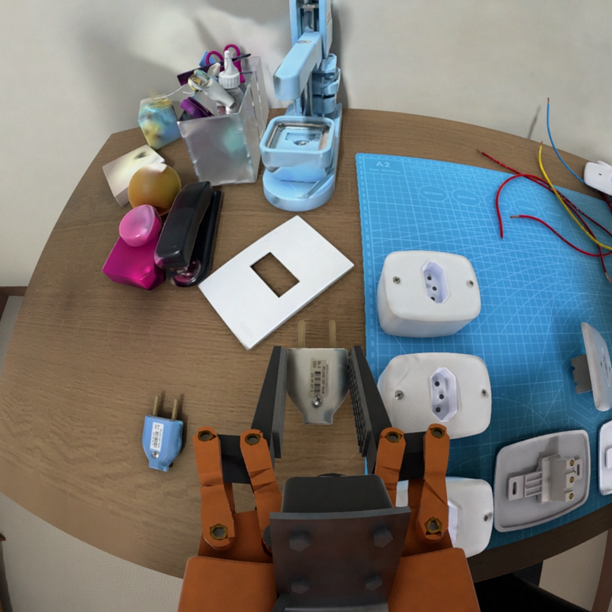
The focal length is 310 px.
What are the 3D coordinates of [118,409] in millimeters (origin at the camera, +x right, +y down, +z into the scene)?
(-174, 96, 238)

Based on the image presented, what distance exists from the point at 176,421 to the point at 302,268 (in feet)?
0.575

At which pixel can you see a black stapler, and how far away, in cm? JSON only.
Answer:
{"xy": [190, 235], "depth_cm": 26.3}

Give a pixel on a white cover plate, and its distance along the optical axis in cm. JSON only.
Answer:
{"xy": [247, 315], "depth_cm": 26.7}

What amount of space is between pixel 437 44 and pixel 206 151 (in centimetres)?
35.7

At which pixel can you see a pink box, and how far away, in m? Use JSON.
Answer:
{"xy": [132, 240], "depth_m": 0.272}

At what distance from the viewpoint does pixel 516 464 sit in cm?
20.0

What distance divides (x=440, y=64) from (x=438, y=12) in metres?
0.088

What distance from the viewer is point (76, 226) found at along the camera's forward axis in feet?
1.109

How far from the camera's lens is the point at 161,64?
338 mm

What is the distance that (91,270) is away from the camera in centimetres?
30.4

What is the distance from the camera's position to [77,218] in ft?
1.132

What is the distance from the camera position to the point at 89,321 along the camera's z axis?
277 millimetres

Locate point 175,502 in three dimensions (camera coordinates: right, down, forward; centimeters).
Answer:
(-10.9, 16.4, 20.4)

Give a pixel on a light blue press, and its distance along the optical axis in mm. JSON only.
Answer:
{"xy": [307, 164], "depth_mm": 282}

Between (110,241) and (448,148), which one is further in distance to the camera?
(448,148)

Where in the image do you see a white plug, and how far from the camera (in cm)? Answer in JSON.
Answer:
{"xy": [315, 379], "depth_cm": 16.9}

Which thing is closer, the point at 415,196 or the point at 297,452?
the point at 297,452

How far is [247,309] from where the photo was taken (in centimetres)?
26.9

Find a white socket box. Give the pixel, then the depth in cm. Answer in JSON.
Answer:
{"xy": [422, 306], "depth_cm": 21.7}

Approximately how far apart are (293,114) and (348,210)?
18.2cm

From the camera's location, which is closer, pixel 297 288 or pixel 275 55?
pixel 297 288

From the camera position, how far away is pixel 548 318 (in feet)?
0.842
